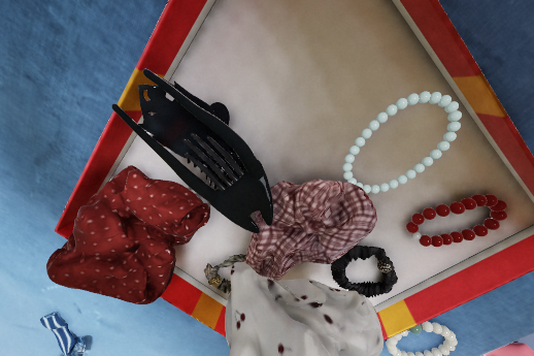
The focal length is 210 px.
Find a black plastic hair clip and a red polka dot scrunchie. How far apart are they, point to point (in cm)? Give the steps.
Black plastic hair clip: at (182, 134), depth ≈ 13.5 cm
Red polka dot scrunchie: at (103, 247), depth ≈ 13.9 cm
Gap across the image ≈ 9.0 cm
Depth gap = 13.9 - 13.5 = 0.4 cm
Straight-line distance = √(gap across the image² + depth gap²) = √(9.0² + 0.4²) = 9.0 cm
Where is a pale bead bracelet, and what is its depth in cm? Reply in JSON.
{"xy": [433, 96], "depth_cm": 12.5}
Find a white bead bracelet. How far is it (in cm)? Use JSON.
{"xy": [427, 354], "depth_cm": 23.9}
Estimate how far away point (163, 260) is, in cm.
15.2
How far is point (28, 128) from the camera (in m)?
0.17
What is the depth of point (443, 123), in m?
0.14
